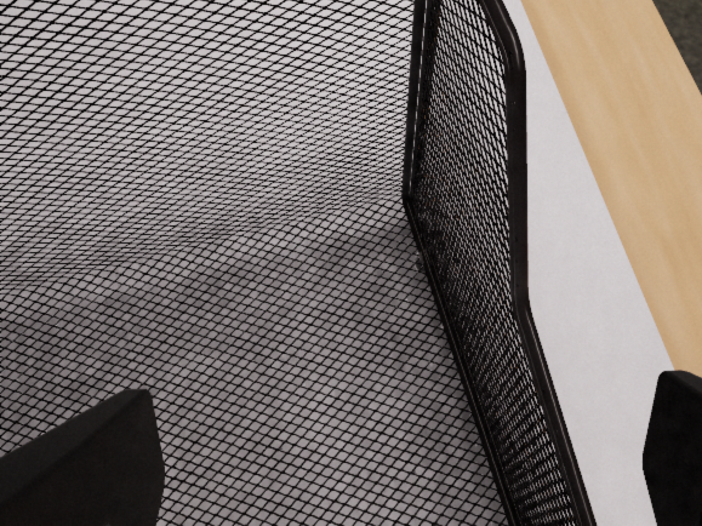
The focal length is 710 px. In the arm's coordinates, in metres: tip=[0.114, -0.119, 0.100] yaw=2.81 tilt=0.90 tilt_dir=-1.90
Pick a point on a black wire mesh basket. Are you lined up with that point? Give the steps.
Black wire mesh basket: pixel (501, 455)
Going straight down, the gripper lands at: (395, 522)
Error right in the image ~ 0.036 m
Error up in the image ~ 0.021 m
Image right, in the arm's axes = (cos(yaw), sin(yaw)) = (cos(2.81), sin(2.81)) = (-0.946, 0.326)
Image up, in the arm's axes = (-sin(yaw), cos(yaw)) = (-0.326, -0.946)
Move = error right * image right + error up * image up = 0.036 * (-0.946, 0.326) + 0.021 * (-0.326, -0.946) = (-0.041, -0.008) m
Target = tip + move = (0.114, -0.119) + (-0.041, -0.008) = (0.073, -0.127) m
Distance to move = sqrt((-0.041)**2 + (-0.008)**2) = 0.042 m
Lined up (within 0.02 m)? 0.042 >= 0.02, so no
